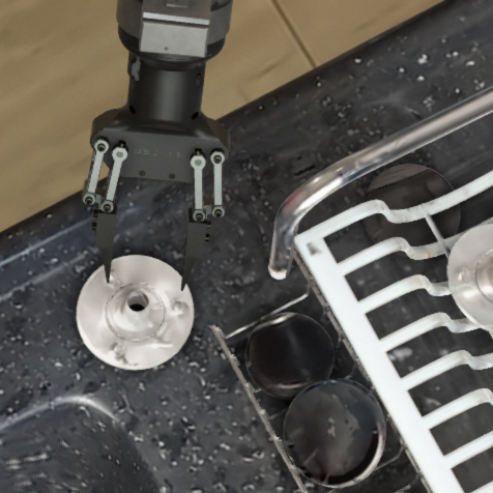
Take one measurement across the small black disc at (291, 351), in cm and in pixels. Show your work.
True size: about 6.1 cm
Endpoints: (250, 376), (326, 331)
Size in the image = sqrt((326 - 250)^2 + (376 - 331)^2) = 88 px
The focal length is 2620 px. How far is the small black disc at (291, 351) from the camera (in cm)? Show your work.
Depth = focal length * true size / size in the image = 2620 * 6.1 / 88 = 181.6 cm
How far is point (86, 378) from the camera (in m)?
1.82
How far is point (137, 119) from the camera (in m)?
1.72
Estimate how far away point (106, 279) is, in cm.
182.8
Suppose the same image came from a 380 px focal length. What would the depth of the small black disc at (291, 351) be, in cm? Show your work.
Depth = focal length * true size / size in the image = 380 * 6.1 / 88 = 26.3 cm
